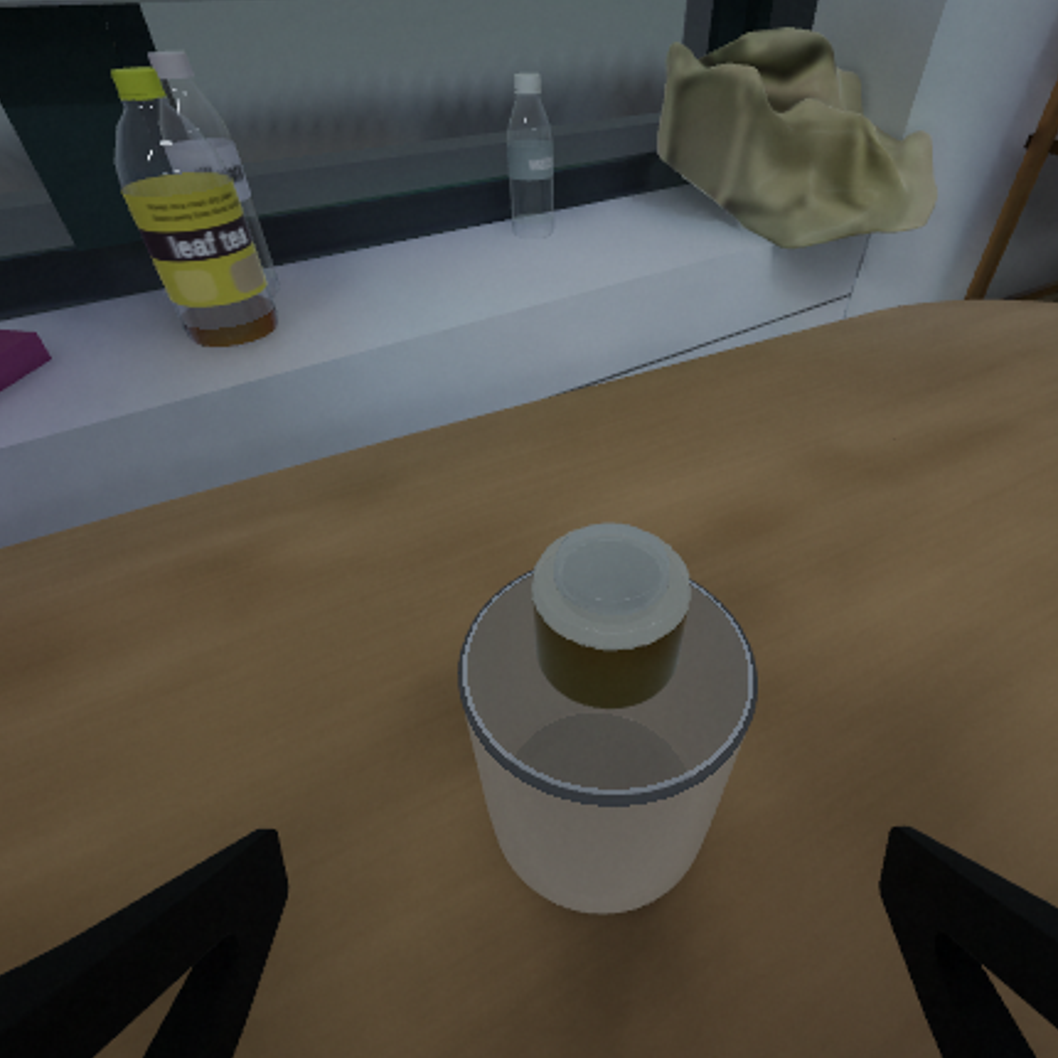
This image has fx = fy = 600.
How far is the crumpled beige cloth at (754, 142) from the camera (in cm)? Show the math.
True span ≈ 27.1 cm
Edge pixels: (659, 156), (876, 125)
Span in the image = √((876 − 659)² + (156 − 125)²) = 219 px
Distance from the camera = focal length × true span ÷ span in the image = 600 × 27.1 ÷ 219 = 74.2 cm
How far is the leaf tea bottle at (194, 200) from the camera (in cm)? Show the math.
True span ≈ 8.5 cm
Edge pixels: (138, 226), (233, 183)
Span in the image = √((233 − 138)² + (226 − 183)²) = 104 px
Distance from the camera = focal length × true span ÷ span in the image = 600 × 8.5 ÷ 104 = 49.0 cm
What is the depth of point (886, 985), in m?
0.154
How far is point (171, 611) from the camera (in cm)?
25.0
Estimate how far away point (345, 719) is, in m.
0.212
